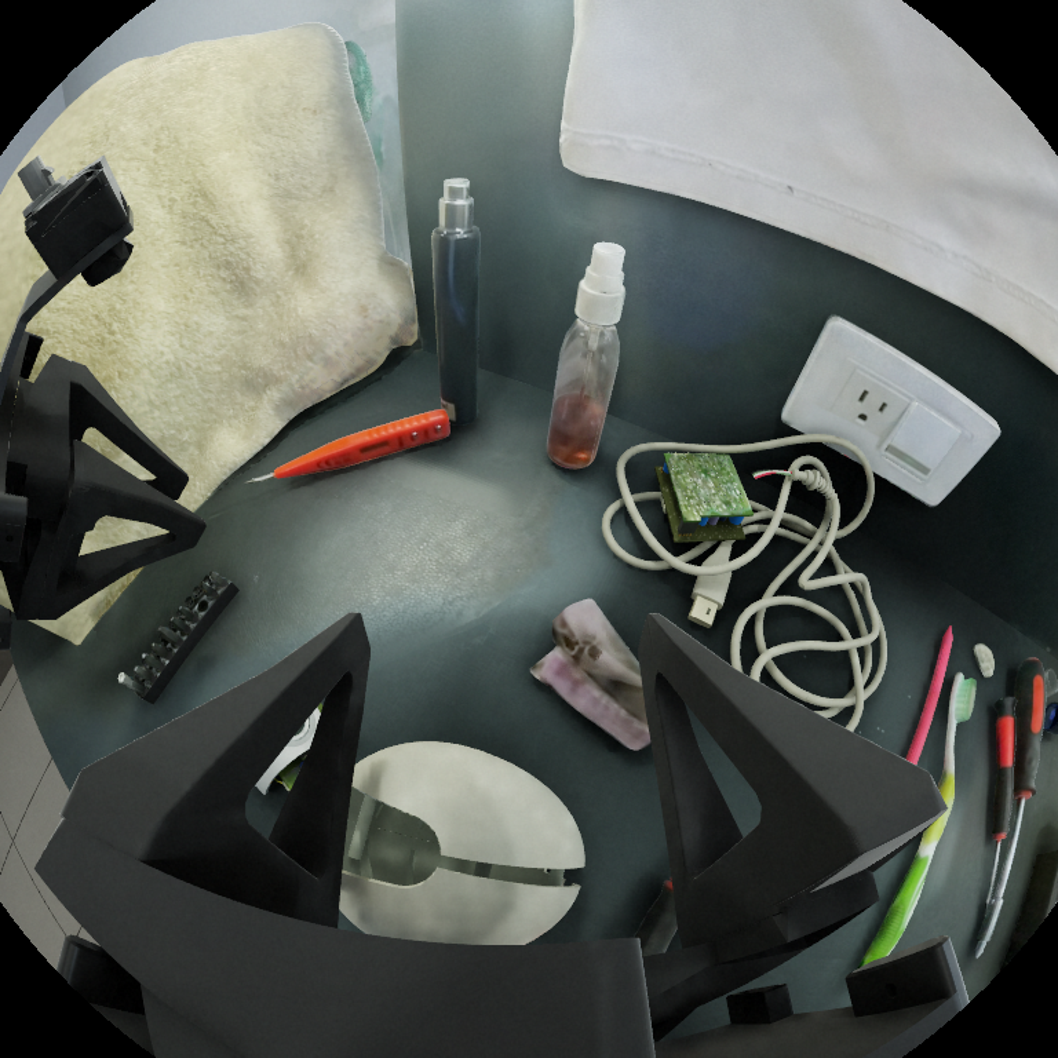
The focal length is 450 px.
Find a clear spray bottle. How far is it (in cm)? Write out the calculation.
Position in the image: (569, 434)
Opposite edges: (553, 390), (610, 399)
Size in pixels = √((610 - 553)² + (399 - 390)²) = 58 px
Physical size ≈ 3.0 cm
Depth = focal length × physical size / size in pixels = 450 × 3.0 / 58 = 23.3 cm
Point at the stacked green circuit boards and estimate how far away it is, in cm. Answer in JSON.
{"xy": [695, 482], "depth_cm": 22.8}
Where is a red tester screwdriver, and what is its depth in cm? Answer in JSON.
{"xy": [424, 426], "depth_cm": 26.3}
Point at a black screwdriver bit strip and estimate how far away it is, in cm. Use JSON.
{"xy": [171, 644], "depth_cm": 17.6}
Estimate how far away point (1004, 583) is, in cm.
19.0
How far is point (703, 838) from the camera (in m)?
0.07
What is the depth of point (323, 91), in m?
0.16
